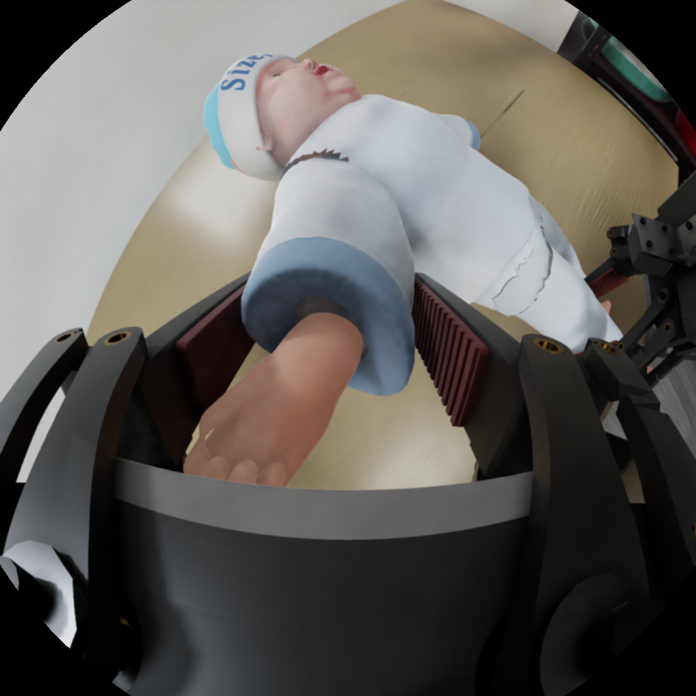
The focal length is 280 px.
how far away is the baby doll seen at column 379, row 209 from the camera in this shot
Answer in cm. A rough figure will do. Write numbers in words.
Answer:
ten centimetres
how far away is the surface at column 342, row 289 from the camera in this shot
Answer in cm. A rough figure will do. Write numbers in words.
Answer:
seven centimetres
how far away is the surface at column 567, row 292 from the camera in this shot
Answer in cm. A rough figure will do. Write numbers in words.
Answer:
fifteen centimetres
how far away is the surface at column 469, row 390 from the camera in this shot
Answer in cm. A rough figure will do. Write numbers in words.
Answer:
six centimetres
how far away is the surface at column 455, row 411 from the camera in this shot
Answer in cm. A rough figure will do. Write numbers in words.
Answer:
six centimetres
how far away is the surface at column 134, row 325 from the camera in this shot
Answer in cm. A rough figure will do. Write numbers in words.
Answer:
thirty-eight centimetres
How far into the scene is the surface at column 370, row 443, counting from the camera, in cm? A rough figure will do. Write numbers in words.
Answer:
thirty-four centimetres
